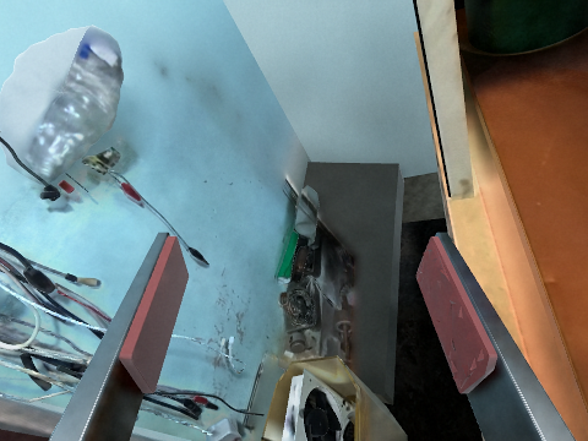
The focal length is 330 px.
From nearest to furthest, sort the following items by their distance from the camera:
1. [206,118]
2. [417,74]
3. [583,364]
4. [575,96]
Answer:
[583,364] < [575,96] < [206,118] < [417,74]

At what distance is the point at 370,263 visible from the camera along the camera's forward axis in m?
1.015

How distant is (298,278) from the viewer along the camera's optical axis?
99.2 cm

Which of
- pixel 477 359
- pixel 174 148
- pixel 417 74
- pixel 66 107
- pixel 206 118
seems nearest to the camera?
pixel 477 359

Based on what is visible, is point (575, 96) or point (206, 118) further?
point (206, 118)

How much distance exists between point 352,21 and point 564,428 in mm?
1019

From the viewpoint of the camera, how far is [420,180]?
1.259 metres

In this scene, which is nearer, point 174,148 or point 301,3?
point 174,148

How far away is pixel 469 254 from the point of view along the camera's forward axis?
238mm

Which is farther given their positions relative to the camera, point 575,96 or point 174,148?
point 174,148

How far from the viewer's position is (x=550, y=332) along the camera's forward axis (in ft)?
0.621

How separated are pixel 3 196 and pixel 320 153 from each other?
1.020 metres

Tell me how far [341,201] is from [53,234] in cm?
87.3

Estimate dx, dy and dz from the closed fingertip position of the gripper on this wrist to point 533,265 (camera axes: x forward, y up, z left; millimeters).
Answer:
(75, -13, -135)

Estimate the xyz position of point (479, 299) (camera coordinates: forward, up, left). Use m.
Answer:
(0.091, -0.022, -0.051)

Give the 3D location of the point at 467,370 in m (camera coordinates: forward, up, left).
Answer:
(0.088, -0.040, -0.046)

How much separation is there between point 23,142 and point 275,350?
0.754 meters

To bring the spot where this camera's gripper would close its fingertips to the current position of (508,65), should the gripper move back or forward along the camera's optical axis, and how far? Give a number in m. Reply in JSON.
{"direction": "forward", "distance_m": 0.181}

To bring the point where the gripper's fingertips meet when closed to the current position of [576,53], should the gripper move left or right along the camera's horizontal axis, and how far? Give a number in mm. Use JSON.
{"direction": "right", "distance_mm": 227}

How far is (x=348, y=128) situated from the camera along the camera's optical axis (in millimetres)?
1170

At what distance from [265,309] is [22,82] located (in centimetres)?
70.5

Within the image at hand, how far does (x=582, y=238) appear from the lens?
0.185 m

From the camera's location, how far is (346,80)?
103.2 centimetres

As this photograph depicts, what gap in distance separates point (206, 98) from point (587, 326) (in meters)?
0.808

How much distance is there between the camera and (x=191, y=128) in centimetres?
73.9

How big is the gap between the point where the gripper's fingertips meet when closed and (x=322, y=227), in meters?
1.016

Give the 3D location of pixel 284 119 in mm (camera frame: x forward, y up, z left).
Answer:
(1165, 358, 34)
